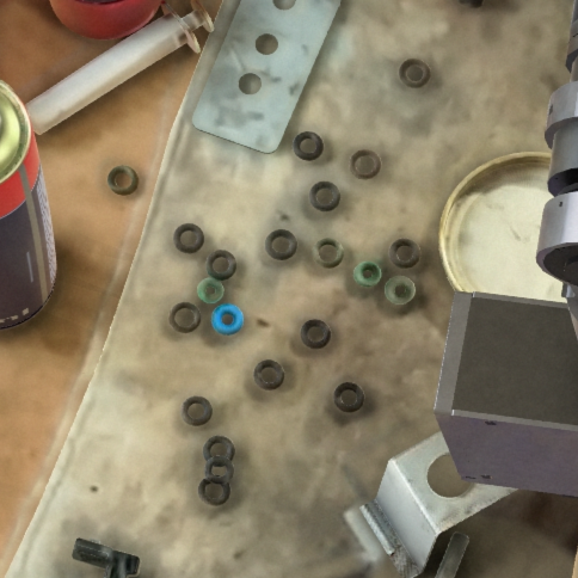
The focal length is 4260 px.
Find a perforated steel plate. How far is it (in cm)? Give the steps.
Location: (306, 20)
Opposite edges: (222, 44), (306, 81)
Span in the image = √((306 - 222)² + (81 - 44)²) = 92 px
Real span ≈ 4.1 cm
Distance from the camera = focal length · real span / span in the image = 4260 · 4.1 / 92 = 189.8 cm
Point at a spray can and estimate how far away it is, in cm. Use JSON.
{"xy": [7, 260], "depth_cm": 177.6}
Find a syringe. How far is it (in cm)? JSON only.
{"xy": [127, 54], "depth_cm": 187.8}
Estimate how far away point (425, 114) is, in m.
1.884
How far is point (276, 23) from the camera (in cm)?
189.4
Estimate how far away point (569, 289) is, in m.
1.312
